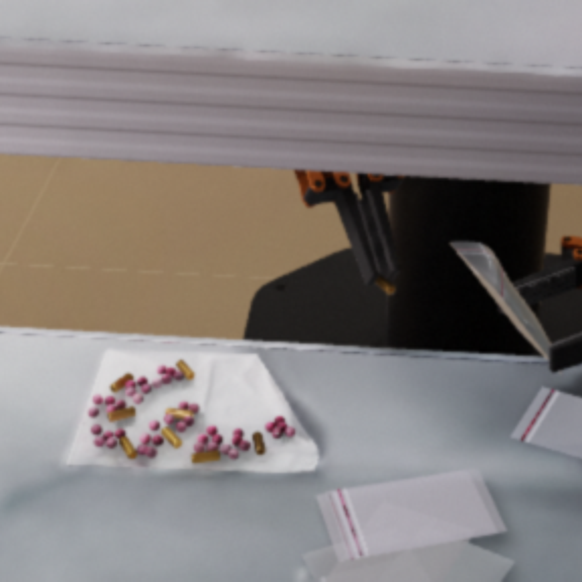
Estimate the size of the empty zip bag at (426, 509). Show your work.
Real size ≈ 10.6 cm
Edges: (337, 524), (490, 499)
Size in the image = √((490 - 337)² + (524 - 499)²) = 155 px
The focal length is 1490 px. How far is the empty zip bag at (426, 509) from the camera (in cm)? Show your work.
Distance = focal length · real size / size in the image = 1490 · 10.6 / 155 = 101.9 cm
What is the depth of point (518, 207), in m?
1.386
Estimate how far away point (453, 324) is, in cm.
144.2
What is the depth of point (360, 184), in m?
1.078
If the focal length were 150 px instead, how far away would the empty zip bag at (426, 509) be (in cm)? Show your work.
Distance = focal length · real size / size in the image = 150 · 10.6 / 155 = 10.3 cm
